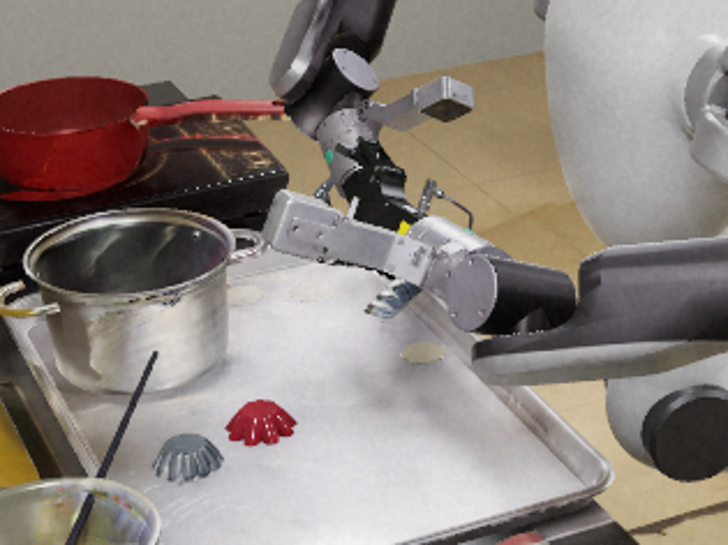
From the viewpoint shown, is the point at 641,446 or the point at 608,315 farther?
the point at 641,446

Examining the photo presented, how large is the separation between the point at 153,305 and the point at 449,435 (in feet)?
1.00

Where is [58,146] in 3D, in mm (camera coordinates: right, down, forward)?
(-332, -137, 2139)

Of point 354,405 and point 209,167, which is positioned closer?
point 354,405

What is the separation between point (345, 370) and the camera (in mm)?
1885

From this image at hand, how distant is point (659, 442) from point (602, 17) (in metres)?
0.43

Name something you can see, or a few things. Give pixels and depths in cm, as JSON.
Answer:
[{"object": "flower mold", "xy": [253, 419], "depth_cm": 176.7}, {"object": "red pot", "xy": [88, 121], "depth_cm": 231.5}, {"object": "steel pot", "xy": [176, 262], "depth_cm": 197.8}]

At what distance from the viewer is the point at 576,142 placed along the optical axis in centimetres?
172.6

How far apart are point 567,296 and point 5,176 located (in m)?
0.97

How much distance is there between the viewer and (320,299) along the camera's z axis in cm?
202.9

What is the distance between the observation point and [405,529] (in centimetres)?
162.0

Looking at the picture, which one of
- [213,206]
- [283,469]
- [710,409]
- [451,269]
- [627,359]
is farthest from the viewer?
[213,206]

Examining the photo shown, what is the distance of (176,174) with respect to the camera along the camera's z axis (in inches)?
87.10

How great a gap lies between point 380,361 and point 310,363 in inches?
2.70

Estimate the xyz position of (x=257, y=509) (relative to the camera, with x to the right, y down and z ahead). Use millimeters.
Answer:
(-92, 205, 1665)

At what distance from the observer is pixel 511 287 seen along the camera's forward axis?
1.37m

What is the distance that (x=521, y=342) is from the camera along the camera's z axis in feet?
4.45

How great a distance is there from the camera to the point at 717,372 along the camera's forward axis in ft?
6.05
